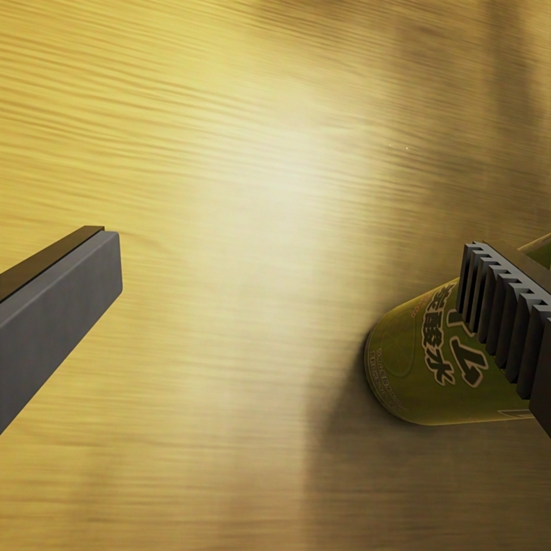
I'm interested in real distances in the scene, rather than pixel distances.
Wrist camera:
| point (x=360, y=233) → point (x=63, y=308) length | 26.0 cm. |
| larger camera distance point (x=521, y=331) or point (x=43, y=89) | Point (x=43, y=89). |
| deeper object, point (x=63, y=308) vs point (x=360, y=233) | Point (x=360, y=233). |
